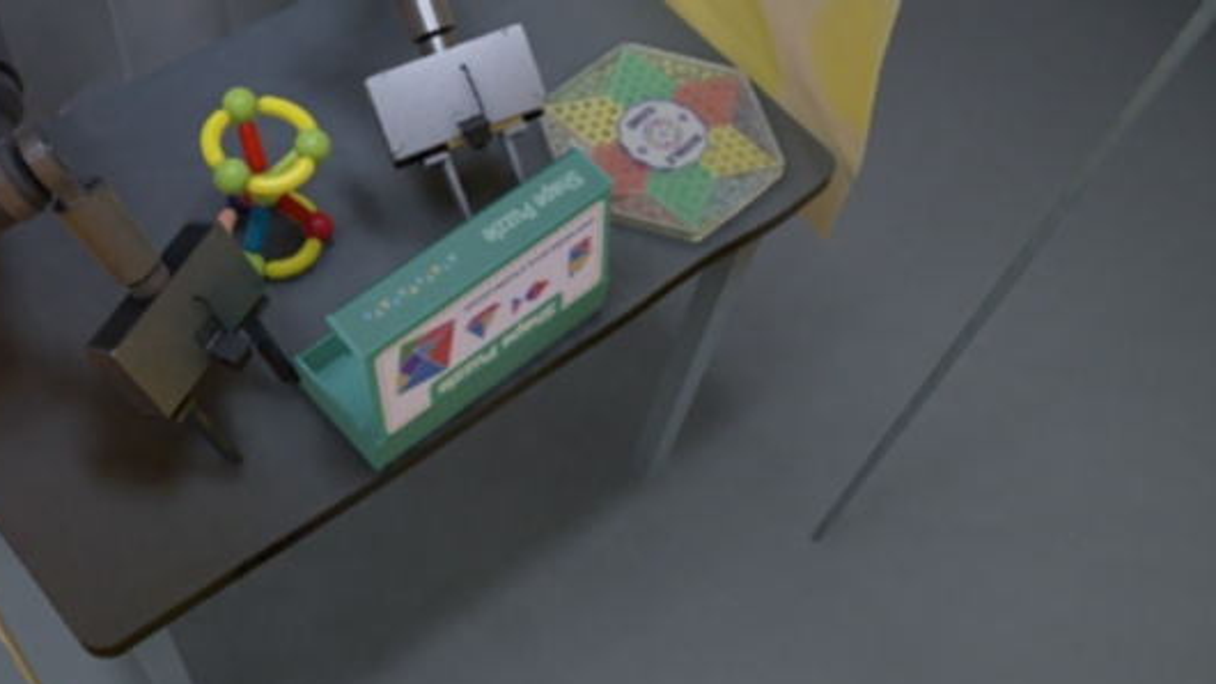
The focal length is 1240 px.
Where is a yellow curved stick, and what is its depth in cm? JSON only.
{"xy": [287, 182], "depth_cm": 117.7}
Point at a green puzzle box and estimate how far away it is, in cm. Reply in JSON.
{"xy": [457, 292], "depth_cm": 110.2}
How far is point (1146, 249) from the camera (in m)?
2.378
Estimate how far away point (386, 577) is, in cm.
196.1
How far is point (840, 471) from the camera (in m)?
2.105
